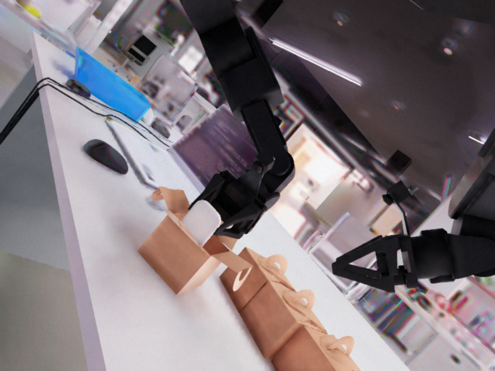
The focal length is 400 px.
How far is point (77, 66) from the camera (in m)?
1.289
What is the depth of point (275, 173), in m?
0.719
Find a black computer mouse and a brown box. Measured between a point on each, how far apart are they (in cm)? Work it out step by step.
Black computer mouse: pixel (102, 151), depth ≈ 82.7 cm
Brown box: pixel (268, 330), depth ≈ 65.2 cm
Difference in the image plane ≈ 46.0 cm
Depth difference = 82.7 - 65.2 = 17.5 cm
Total distance = sqrt(difference in the image plane^2 + depth difference^2) = sqrt(46.0^2 + 17.5^2) = 49.2 cm
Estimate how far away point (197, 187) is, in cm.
116.4
